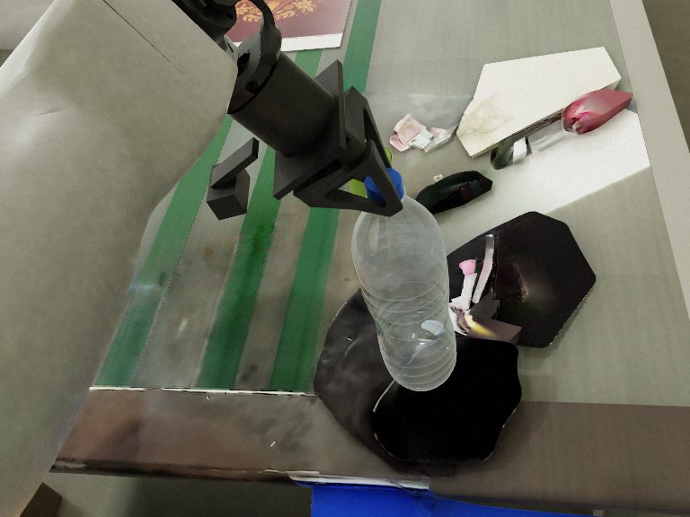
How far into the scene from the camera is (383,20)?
138.8 cm

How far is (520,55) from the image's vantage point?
1.220 meters

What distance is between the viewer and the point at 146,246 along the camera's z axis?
41.43 inches

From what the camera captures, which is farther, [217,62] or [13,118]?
[217,62]

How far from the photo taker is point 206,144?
1.026 ft

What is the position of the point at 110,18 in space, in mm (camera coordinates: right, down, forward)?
(-106, -109, 293)

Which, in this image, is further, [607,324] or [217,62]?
[607,324]

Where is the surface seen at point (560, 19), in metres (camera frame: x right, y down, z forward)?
(0.423, -0.471, 1.276)

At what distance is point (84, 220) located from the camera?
232 millimetres

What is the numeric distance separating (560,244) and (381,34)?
0.672m

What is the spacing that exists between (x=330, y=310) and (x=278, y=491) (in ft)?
3.038

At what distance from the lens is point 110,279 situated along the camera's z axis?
24.1 cm

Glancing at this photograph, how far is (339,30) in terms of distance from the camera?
1.383 meters

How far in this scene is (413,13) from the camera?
1386 millimetres

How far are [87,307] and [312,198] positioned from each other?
0.876 feet

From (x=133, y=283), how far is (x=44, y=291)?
829mm

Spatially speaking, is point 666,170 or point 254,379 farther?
point 666,170
